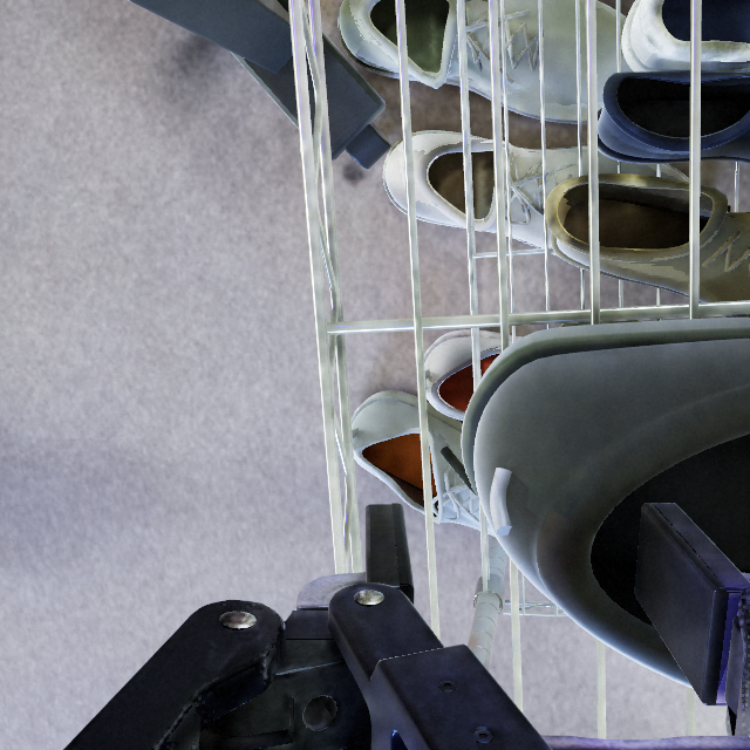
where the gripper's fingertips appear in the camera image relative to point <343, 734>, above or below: Above.
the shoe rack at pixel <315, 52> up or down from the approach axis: Up.
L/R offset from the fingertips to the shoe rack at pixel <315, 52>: Left by 4.9 cm.
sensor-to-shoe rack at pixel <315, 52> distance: 28.3 cm.
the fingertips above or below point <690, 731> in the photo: Above.
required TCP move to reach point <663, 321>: Right by 6.1 cm, then up by 3.6 cm, then forward by 8.6 cm.
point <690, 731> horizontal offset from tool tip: Right by 8.3 cm.
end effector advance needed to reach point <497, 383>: 7.6 cm.
